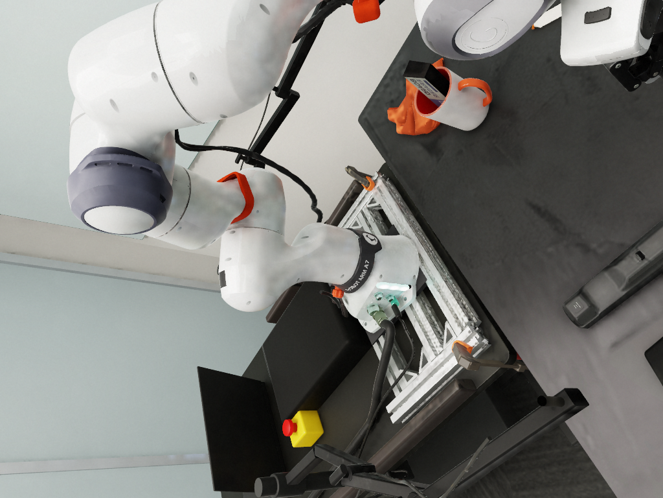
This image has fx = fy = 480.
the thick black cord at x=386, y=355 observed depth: 94.3 centimetres
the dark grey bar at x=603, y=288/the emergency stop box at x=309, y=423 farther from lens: the emergency stop box
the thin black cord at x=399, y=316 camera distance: 93.7 centimetres
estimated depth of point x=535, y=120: 81.9 centimetres
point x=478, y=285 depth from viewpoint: 85.8 centimetres
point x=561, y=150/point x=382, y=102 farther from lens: point x=382, y=102
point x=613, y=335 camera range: 65.6 centimetres
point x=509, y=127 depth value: 86.3 centimetres
